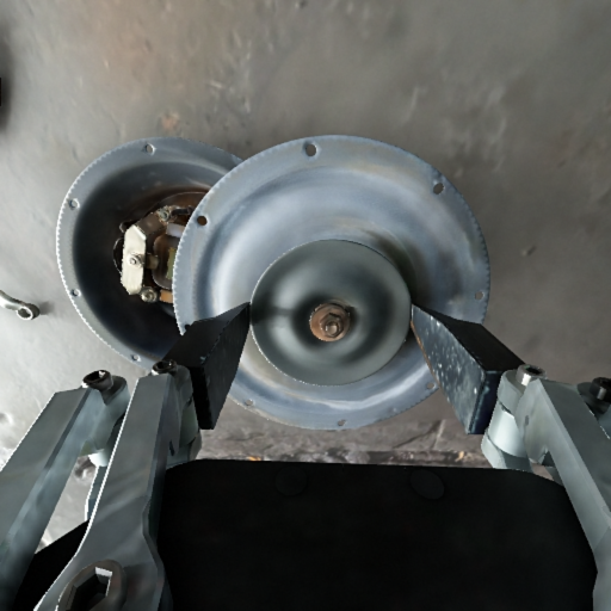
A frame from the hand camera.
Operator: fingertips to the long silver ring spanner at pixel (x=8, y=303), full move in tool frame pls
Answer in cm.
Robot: left: 21.0 centimetres; down: 2.4 centimetres; forward: 5.6 centimetres
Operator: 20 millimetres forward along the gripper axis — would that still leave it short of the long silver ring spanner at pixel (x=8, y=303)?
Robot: yes
